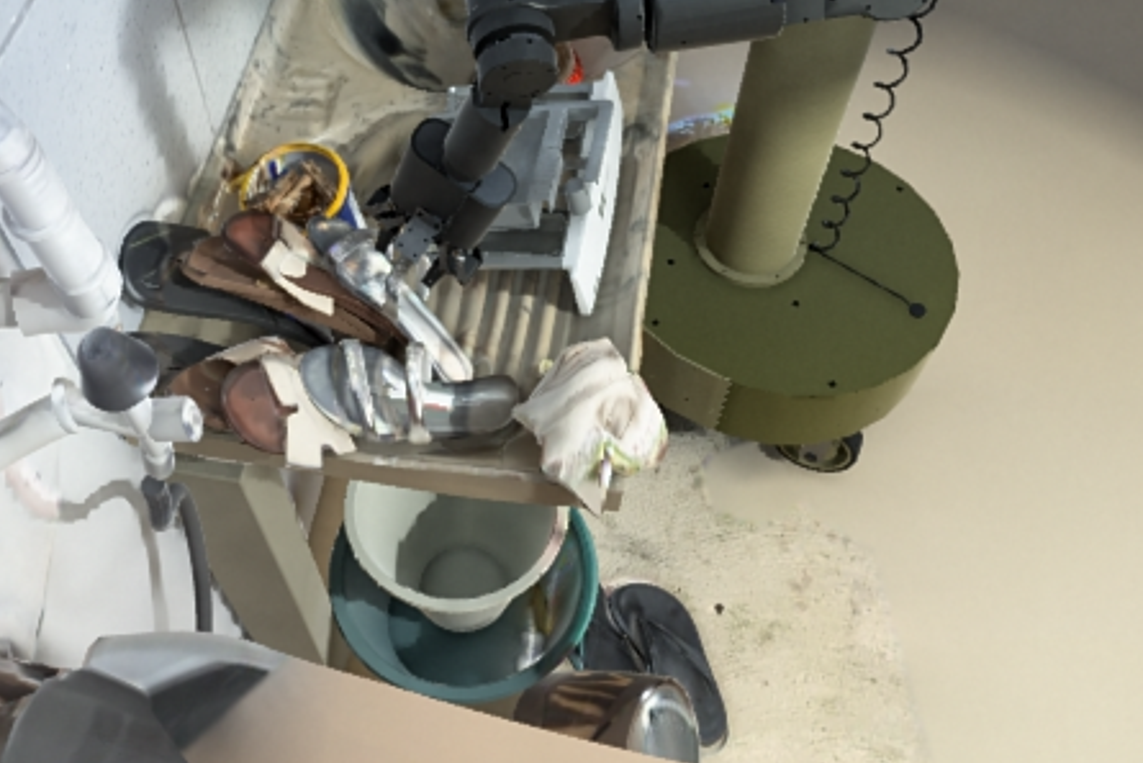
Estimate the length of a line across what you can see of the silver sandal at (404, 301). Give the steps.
Actual span ≈ 22.7 cm
Edges: (321, 216), (472, 370)
Span in the image = √((472 − 321)² + (370 − 216)²) = 216 px
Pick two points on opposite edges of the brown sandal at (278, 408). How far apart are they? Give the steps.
Actual span ≈ 12.0 cm
Edges: (249, 359), (314, 469)
Span in the image = √((314 − 249)² + (469 − 359)²) = 128 px
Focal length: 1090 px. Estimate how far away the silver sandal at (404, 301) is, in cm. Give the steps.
Distance = focal length × actual span / span in the image = 1090 × 22.7 / 216 = 114.6 cm
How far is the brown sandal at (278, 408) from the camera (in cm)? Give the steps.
Distance = focal length × actual span / span in the image = 1090 × 12.0 / 128 = 102.2 cm
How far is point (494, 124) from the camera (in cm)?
80.6
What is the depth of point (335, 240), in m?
1.134
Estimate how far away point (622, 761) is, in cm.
80.0
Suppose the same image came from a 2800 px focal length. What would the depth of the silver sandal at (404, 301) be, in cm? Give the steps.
Distance = focal length × actual span / span in the image = 2800 × 22.7 / 216 = 294.3 cm
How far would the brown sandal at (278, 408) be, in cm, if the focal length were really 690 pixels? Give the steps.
Distance = focal length × actual span / span in the image = 690 × 12.0 / 128 = 64.7 cm
